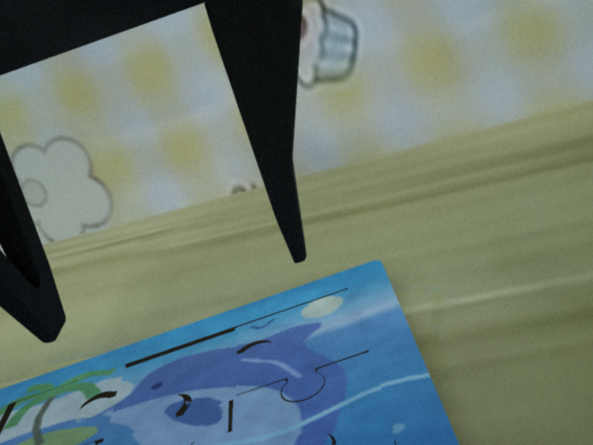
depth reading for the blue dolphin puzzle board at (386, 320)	0.218 m
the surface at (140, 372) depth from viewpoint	0.240 m
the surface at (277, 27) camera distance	0.160 m
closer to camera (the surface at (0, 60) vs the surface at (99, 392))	the surface at (0, 60)
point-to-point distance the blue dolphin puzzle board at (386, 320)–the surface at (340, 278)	0.037 m
